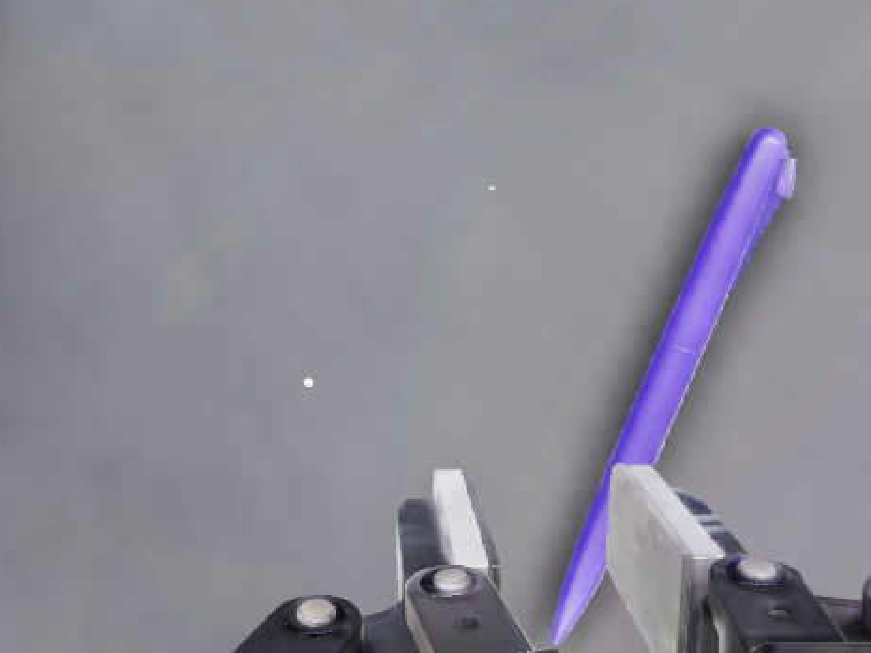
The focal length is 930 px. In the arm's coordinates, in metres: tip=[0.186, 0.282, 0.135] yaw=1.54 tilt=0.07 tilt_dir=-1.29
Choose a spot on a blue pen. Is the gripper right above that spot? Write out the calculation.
Blue pen: pixel (766, 151)
Where the gripper would land: (503, 388)
Gap right in the image ≈ 0.056 m
Gap up in the image ≈ 0.060 m
Image right, in the arm's axes = (cos(yaw), sin(yaw)) = (cos(1.54), sin(1.54)) = (0.031, 1.000)
Image up, in the arm's axes = (-sin(yaw), cos(yaw)) = (-1.000, 0.031)
Move = gap right × image right + gap up × image up = 0.056 × (0.031, 1.000) + 0.060 × (-1.000, 0.031) = (-0.058, 0.058) m
Goal = tip + move = (0.186, 0.282) + (-0.058, 0.058) = (0.128, 0.340) m
Distance to move = √((-0.058)² + 0.058²) = 0.082 m
Lined up (within 0.02 m)? 0.082 ≥ 0.02, so no
